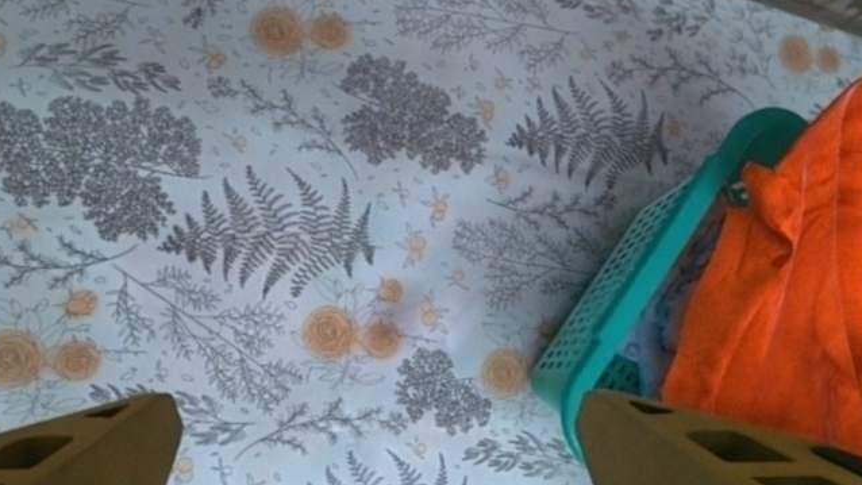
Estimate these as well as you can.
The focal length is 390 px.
gripper aim correction toward the teal plastic basket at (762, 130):
24 centimetres to the right, 3 centimetres up
the spot at (49, 254) lateral side vs the fingertips:
left
the spot at (708, 149) sideways distance from gripper:
31 centimetres to the right
